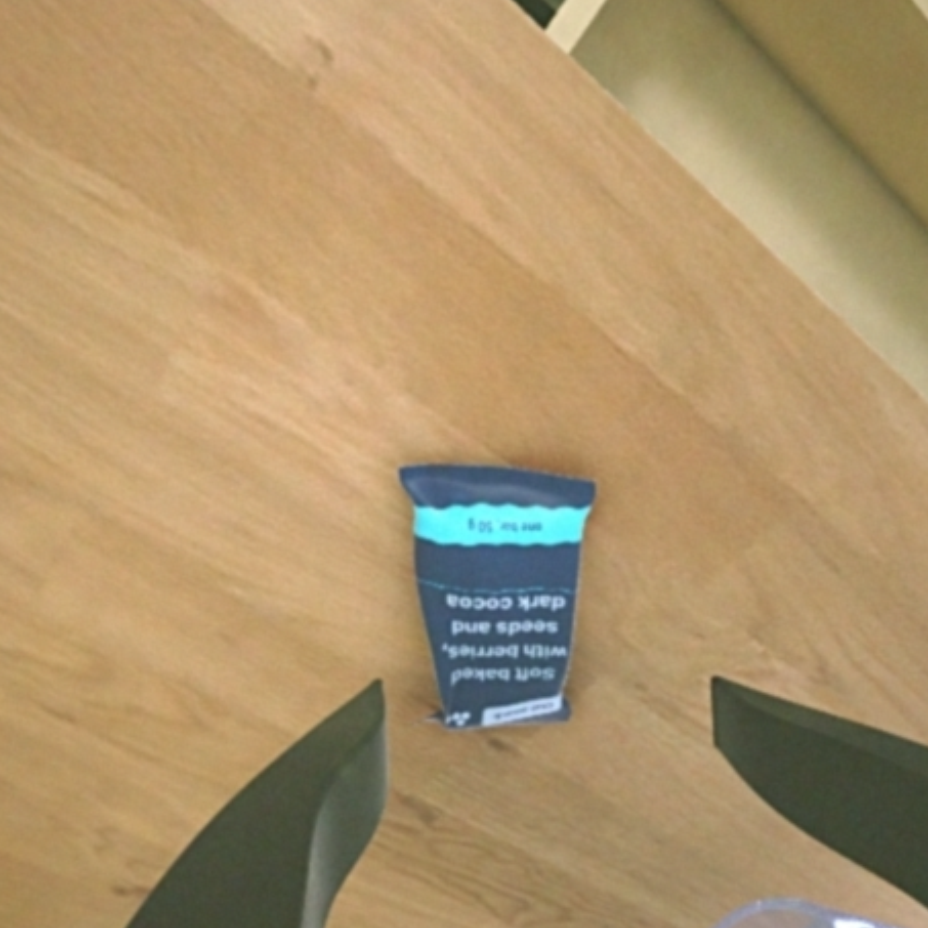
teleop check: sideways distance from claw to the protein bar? About 0.013 m left.
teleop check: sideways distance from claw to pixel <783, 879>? About 0.149 m right.
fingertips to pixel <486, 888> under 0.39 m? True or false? True
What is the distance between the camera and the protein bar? The protein bar sits about 0.198 m away.
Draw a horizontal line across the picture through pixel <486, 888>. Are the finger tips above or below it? In the picture, the finger tips are above pixel <486, 888>.
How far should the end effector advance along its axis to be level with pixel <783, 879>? Approx. 0.147 m.
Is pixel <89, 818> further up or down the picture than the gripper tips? Pixel <89, 818> is further down in the picture.
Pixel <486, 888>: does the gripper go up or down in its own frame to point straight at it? It's down.
